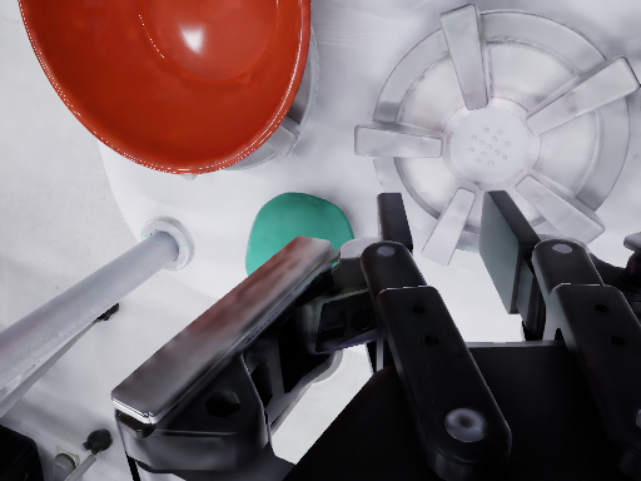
Between the spot at 339,322 and the spot at 69,209, how far is it? Report lengths in centimeters.

106.6 centimetres.

i need the depth for the spot at 339,322
Report lengths in centimeters.

12.2 centimetres.

distance the spot at 376,99 and the spot at 635,274
Report lengths in centimeters.

21.3 centimetres.

Does the spot at 223,415 lie farther from the camera than the spot at 69,209?

No.

Depth ordering question: the spot at 635,274 in front of the spot at 497,476 relative to the camera?

No.

